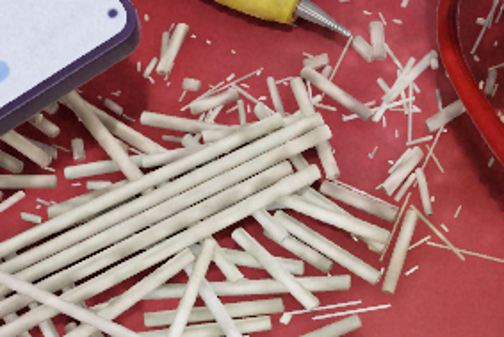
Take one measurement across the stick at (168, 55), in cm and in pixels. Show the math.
Physical span ≈ 2.2 cm
Edge pixels: (159, 74), (185, 23)
Apparent span = √((185 − 159)² + (74 − 23)²) = 57 px
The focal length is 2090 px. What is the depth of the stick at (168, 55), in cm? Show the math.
Distance = focal length × physical span / apparent span = 2090 × 2.2 / 57 = 80.7 cm
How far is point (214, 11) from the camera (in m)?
0.801
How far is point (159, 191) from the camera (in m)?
0.757
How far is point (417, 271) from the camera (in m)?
0.752
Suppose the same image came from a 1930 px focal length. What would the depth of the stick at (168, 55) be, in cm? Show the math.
Distance = focal length × physical span / apparent span = 1930 × 2.2 / 57 = 74.5 cm
